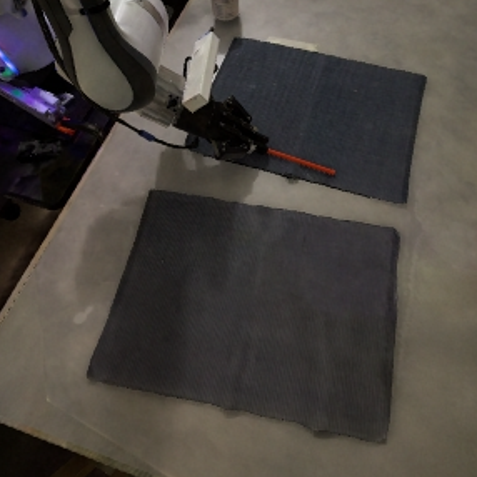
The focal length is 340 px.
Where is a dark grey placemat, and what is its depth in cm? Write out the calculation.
Location: (189, 331)
Opposite edges: (120, 282), (394, 337)
Size in pixels = sqrt((394 - 120)^2 + (337 - 282)^2) = 279 px
Physical size: about 44.5 cm
Distance = focal length * physical size / size in pixels = 340 * 44.5 / 279 = 54.2 cm
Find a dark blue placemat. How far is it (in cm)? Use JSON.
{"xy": [307, 99], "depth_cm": 71.5}
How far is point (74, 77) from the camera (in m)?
0.39
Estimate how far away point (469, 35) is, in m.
0.79
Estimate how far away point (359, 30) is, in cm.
80.0
